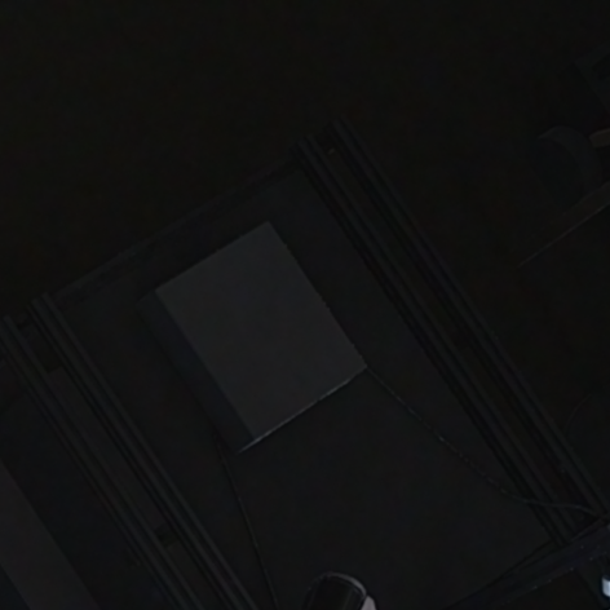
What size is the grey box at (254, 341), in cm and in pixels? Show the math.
Physical size ≈ 26.2 cm
Opposite edges: (200, 259), (301, 412)
Size in pixels = sqrt((301 - 200)^2 + (412 - 259)^2) = 183 px
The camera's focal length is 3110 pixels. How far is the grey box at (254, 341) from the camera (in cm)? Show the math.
Depth = focal length * physical size / size in pixels = 3110 * 26.2 / 183 = 445.3 cm
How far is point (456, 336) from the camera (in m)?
4.668
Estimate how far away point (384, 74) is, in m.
5.633
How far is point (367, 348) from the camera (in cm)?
459.6
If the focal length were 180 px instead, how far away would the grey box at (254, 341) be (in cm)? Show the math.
Depth = focal length * physical size / size in pixels = 180 * 26.2 / 183 = 25.8 cm
